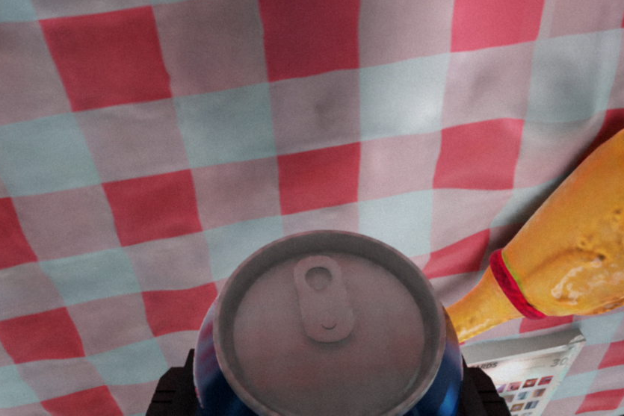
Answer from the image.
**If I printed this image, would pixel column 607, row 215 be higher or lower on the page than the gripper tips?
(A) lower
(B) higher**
B

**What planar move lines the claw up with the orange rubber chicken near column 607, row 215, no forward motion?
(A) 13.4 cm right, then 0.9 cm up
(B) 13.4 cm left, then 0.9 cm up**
A

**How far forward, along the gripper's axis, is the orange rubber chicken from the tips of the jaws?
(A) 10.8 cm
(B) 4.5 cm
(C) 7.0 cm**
A

